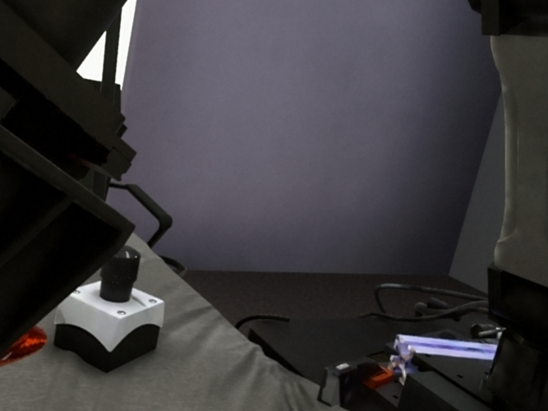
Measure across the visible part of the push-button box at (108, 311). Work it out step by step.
Physical size ~ 9.1 cm
Edges: (84, 285), (146, 353)
Size in the image = sqrt((146 - 84)**2 + (353 - 285)**2) = 92 px
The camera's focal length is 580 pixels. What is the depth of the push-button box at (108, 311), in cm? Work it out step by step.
Distance from the camera = focal length * physical size / size in the image = 580 * 9.1 / 92 = 57.4 cm
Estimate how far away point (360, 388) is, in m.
0.599
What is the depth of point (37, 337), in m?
0.199
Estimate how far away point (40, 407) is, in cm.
46.4
